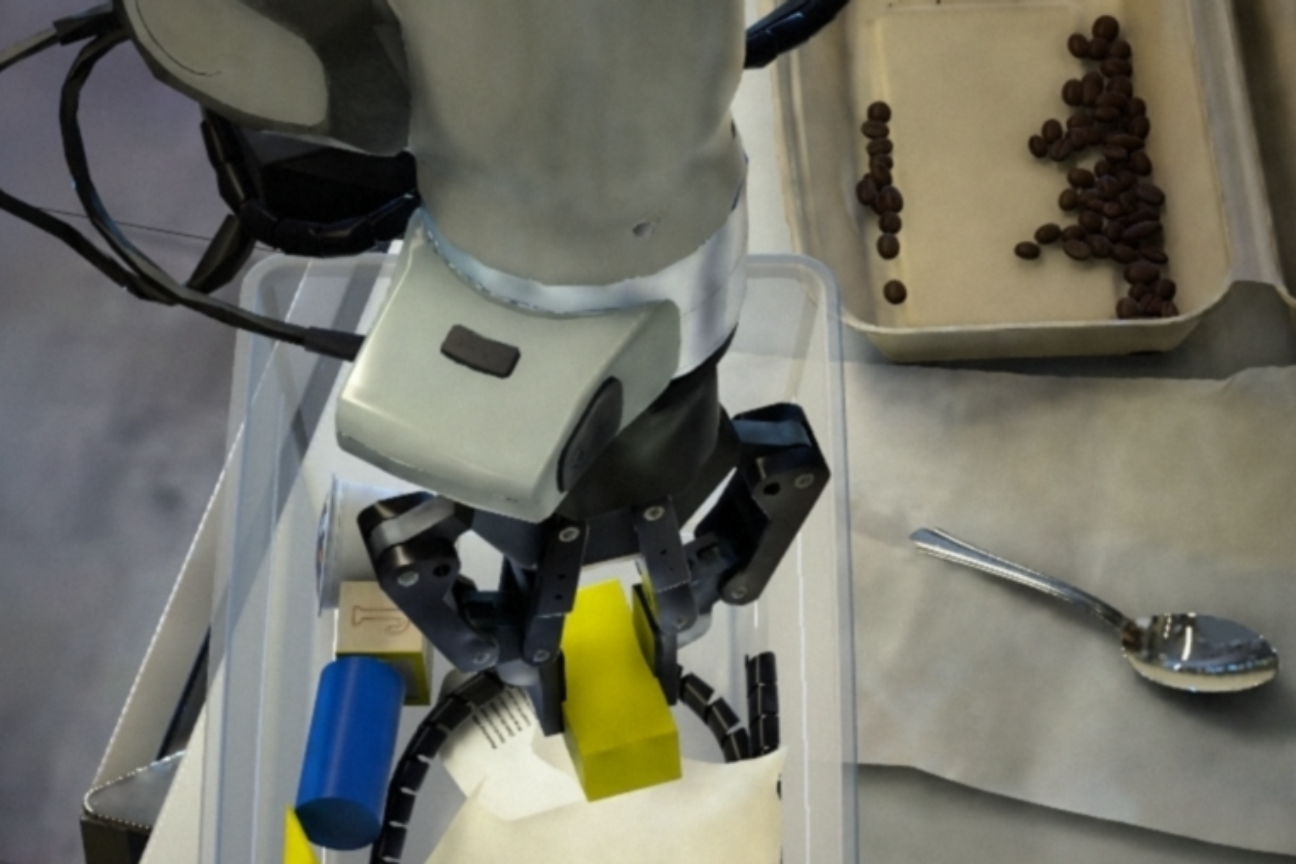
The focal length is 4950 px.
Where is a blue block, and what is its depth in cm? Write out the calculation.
Pixel: (347, 745)
Edges: (331, 850), (367, 656)
Size in pixels = √((367 - 331)² + (850 - 656)²) = 197 px
Actual size ≈ 6.6 cm
Depth = focal length × actual size / size in pixels = 4950 × 6.6 / 197 = 165.8 cm
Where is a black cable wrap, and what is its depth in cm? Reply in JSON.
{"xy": [393, 842], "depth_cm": 161.6}
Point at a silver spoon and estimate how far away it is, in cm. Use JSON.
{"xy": [1215, 645], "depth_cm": 167.4}
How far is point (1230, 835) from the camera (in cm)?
162.3
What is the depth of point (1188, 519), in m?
1.712
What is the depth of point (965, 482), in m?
1.727
